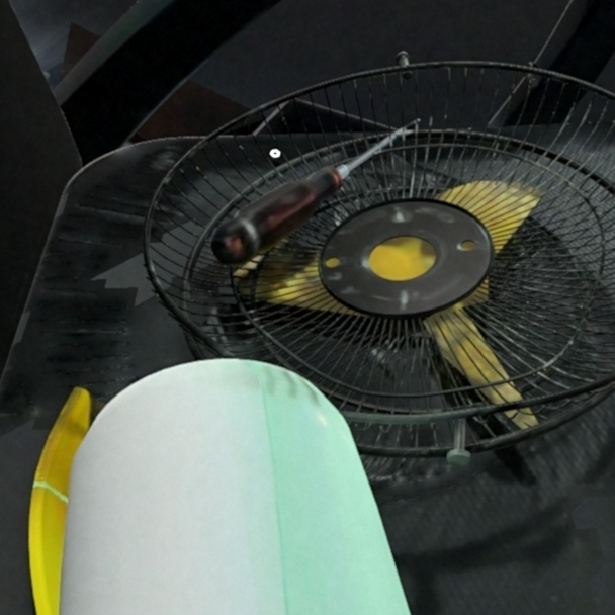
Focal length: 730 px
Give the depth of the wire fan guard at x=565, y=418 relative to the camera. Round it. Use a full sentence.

From the lens, the wire fan guard at x=565, y=418 is about 32 centimeters away.

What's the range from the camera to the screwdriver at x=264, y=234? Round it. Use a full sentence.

The screwdriver at x=264, y=234 lies at roughly 42 centimeters from the camera.

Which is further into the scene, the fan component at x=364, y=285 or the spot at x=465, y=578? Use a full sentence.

Seen from the camera, of the fan component at x=364, y=285 and the spot at x=465, y=578 the further one is the fan component at x=364, y=285.

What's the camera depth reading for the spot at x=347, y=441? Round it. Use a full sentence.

The spot at x=347, y=441 lies at roughly 26 centimeters from the camera.

